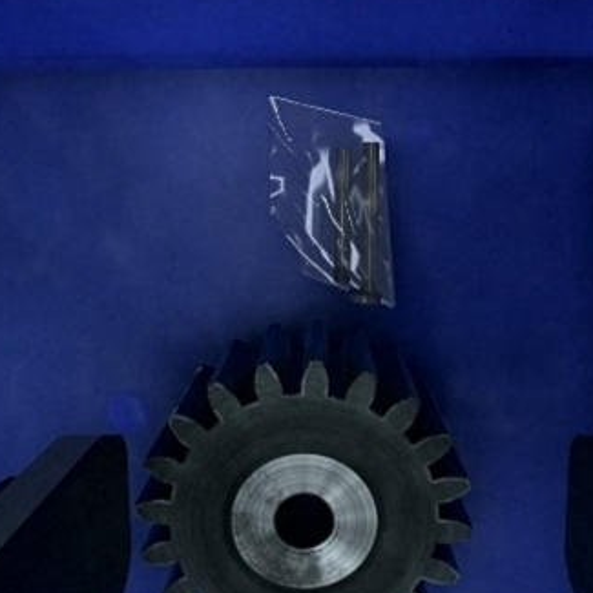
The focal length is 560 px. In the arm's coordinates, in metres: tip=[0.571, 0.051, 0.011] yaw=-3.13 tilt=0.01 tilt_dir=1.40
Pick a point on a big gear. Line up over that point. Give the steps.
Big gear: at (241, 468)
Where the gripper would land: (345, 468)
Offset right in the image ≈ -0.015 m
Offset up in the image ≈ 0.000 m
Image right, in the arm's axes = (cos(yaw), sin(yaw)) = (cos(-3.13), sin(-3.13)) = (-1.000, -0.012)
Image up, in the arm's axes = (-sin(yaw), cos(yaw)) = (0.012, -1.000)
Move = offset right · image right + offset up · image up = -0.015 · (-1.000, -0.012) + 0.000 · (0.012, -1.000) = (0.015, 0.000) m
Target = tip + move = (0.571, 0.051) + (0.015, 0.000) = (0.586, 0.051) m
Distance to move = √(0.015² + 0.000²) = 0.015 m
Lined up already (within 0.02 m)? 0.015 < 0.02, so yes
